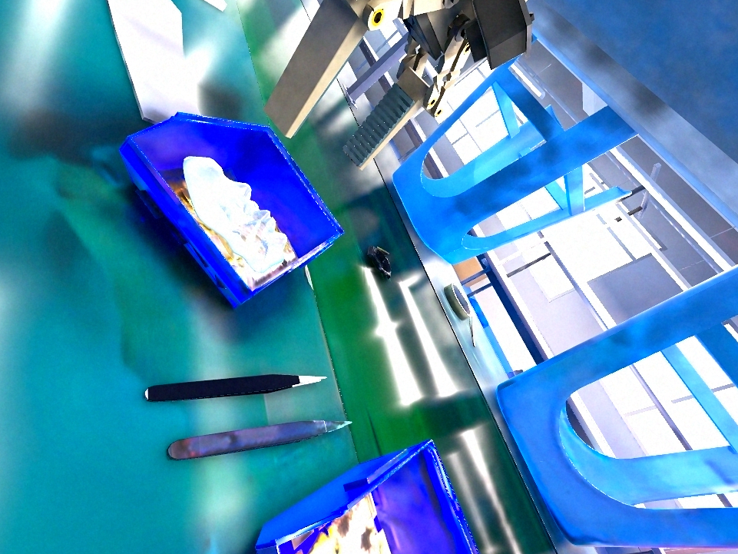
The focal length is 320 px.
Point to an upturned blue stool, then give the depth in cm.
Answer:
(490, 179), 69.8 cm

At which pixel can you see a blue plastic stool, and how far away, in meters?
(533,402), 0.574 meters

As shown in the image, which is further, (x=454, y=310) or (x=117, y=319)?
(x=454, y=310)

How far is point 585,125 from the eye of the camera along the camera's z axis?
23.76 inches

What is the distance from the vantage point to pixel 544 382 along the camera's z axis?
0.572 m

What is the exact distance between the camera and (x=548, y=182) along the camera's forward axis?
67.0 cm

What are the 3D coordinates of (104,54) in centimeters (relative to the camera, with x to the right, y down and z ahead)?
(-19.9, -16.8, 23.9)

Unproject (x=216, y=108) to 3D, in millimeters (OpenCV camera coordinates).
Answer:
(-158, -174, 331)

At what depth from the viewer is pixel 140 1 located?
0.311 meters

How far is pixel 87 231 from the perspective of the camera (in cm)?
16.5

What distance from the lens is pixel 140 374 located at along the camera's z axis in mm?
151

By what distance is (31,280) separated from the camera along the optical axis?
0.135m

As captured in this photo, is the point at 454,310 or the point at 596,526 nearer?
the point at 596,526

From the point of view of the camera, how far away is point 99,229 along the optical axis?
17.0cm

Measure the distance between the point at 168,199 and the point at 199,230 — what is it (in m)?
0.023

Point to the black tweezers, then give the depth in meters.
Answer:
(174,395), 0.156 meters

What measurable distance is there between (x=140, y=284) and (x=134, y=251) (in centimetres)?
2.1

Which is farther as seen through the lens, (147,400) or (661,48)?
(661,48)

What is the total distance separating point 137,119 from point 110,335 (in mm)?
173

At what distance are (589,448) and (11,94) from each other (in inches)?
39.89

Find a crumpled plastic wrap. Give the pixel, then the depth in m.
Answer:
(213, 198), 0.197 m

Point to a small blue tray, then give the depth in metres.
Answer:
(450, 547), 0.199 metres
